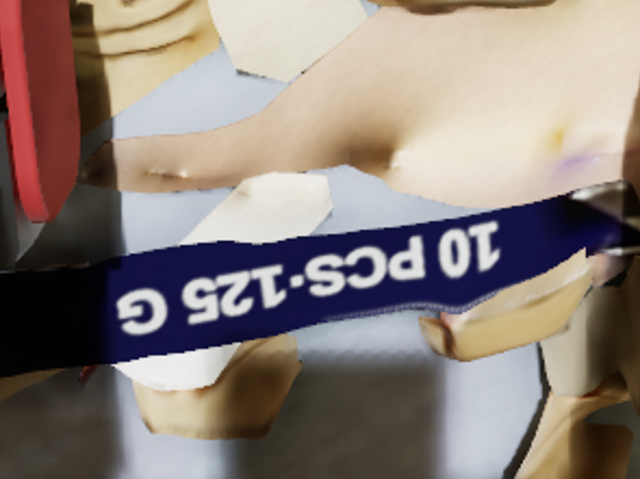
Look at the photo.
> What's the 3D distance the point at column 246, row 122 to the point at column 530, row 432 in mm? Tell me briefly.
~99 millimetres
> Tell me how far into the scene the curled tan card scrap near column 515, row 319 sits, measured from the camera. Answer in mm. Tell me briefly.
About 220 millimetres.
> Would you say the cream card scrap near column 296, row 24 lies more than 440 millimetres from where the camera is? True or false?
False
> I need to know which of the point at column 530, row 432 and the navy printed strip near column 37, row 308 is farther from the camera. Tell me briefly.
The point at column 530, row 432 sits farther back.
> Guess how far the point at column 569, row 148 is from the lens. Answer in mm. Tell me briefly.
The camera is 219 millimetres from the point at column 569, row 148.
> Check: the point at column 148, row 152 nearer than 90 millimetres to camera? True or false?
False
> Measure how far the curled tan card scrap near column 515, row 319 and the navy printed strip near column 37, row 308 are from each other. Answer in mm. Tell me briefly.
They're about 87 millimetres apart.
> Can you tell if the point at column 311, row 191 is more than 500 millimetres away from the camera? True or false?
False
